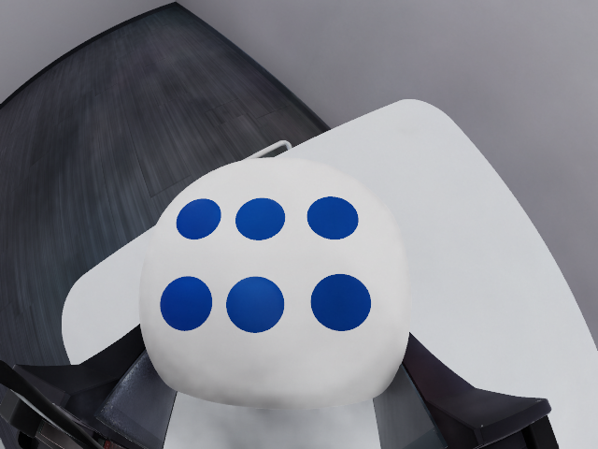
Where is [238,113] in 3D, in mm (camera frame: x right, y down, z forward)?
(-288, -530, 1151)

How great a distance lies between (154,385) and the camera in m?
0.068

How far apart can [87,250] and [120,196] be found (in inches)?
10.56

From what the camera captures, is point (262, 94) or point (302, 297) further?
point (262, 94)

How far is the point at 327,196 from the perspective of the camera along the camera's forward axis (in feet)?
0.264

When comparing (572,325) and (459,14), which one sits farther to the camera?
(459,14)

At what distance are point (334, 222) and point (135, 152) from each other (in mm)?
1273

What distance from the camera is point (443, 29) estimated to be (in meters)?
0.421

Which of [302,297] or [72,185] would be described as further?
[72,185]

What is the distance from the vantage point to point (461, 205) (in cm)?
21.3

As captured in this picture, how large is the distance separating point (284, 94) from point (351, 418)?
4.435ft

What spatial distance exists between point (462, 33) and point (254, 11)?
3.465 ft

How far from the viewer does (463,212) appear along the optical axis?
0.688 ft

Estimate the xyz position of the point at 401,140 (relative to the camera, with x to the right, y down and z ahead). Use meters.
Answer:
(0.103, -0.084, 0.240)

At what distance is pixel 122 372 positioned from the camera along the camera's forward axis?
0.182 ft

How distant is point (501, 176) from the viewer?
0.505 metres

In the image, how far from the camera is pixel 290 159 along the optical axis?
8.9 centimetres
